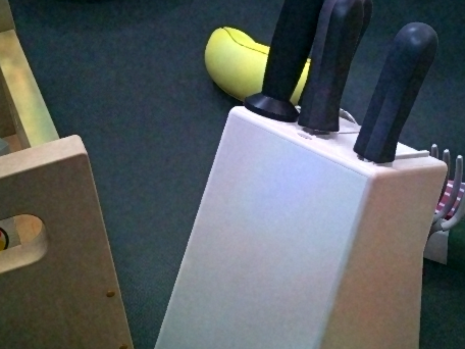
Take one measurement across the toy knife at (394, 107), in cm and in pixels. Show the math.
Actual size ≈ 5.0 cm
Endpoints: (390, 162), (401, 28)
Apparent size = √((401 − 390)² + (162 − 28)²) = 134 px
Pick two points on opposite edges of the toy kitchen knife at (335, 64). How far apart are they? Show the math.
Actual size ≈ 1.5 cm
Endpoints: (311, 59), (349, 67)
Apparent size = √((349 − 311)² + (67 − 59)²) = 39 px
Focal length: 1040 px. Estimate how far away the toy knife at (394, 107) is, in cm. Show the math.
Depth = focal length × actual size / apparent size = 1040 × 5.0 / 134 = 38.8 cm
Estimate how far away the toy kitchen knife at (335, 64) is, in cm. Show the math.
Depth = focal length × actual size / apparent size = 1040 × 1.5 / 39 = 40.0 cm
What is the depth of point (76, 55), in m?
0.690
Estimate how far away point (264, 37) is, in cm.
69.1
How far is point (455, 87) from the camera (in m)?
0.636
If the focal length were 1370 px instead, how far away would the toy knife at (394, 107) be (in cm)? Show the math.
Depth = focal length × actual size / apparent size = 1370 × 5.0 / 134 = 51.1 cm
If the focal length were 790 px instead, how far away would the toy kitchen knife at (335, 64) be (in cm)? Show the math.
Depth = focal length × actual size / apparent size = 790 × 1.5 / 39 = 30.4 cm
